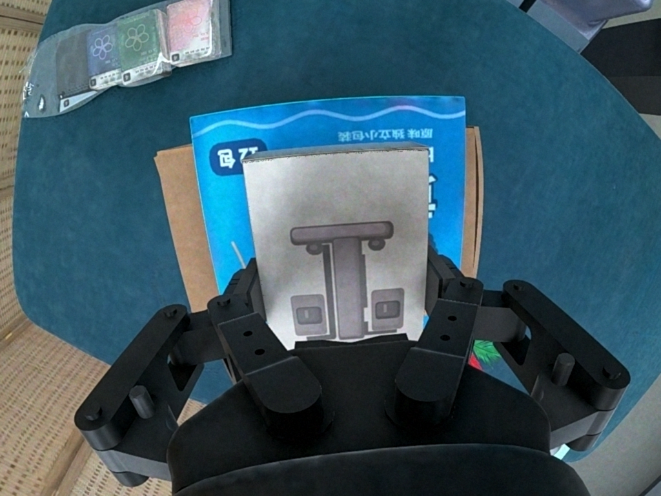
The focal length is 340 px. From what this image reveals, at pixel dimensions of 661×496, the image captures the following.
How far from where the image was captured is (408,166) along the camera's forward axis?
118 mm

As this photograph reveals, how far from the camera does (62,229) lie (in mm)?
388

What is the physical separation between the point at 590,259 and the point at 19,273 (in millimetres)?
921

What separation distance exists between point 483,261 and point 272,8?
394 millimetres

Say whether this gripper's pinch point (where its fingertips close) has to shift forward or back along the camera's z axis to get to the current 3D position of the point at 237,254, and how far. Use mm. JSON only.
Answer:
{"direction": "forward", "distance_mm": 22}

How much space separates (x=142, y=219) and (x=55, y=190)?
154 mm

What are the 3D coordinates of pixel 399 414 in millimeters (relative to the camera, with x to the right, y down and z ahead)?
(14, 33, 62)

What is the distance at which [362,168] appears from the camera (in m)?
0.12

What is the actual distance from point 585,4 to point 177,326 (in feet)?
2.23

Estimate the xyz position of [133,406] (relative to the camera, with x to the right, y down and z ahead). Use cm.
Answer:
(-4.9, 4.0, 7.0)

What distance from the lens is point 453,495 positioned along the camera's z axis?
0.94 inches

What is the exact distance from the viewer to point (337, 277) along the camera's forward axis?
134 mm

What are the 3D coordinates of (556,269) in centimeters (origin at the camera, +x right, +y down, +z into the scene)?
(32.4, 3.1, 42.0)

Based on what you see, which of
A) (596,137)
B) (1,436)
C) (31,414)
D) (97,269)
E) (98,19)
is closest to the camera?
(98,19)

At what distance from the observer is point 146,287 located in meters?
0.42

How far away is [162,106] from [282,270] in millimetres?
319

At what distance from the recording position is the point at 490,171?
37.2 centimetres

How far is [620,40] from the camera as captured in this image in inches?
16.69

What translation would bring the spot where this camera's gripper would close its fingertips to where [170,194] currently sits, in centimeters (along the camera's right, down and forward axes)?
(-11.6, -4.8, 6.1)

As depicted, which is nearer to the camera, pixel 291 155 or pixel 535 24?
pixel 291 155

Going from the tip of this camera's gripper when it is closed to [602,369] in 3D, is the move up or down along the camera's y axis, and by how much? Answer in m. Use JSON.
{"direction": "down", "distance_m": 0.019}

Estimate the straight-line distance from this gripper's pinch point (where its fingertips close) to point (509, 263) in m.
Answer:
0.35

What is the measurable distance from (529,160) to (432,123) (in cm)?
29.1

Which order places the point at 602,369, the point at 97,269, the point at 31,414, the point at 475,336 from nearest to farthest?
1. the point at 602,369
2. the point at 475,336
3. the point at 97,269
4. the point at 31,414

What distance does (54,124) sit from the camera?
0.34 meters

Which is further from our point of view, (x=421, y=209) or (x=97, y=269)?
(x=97, y=269)

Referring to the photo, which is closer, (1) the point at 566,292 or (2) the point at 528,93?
(2) the point at 528,93
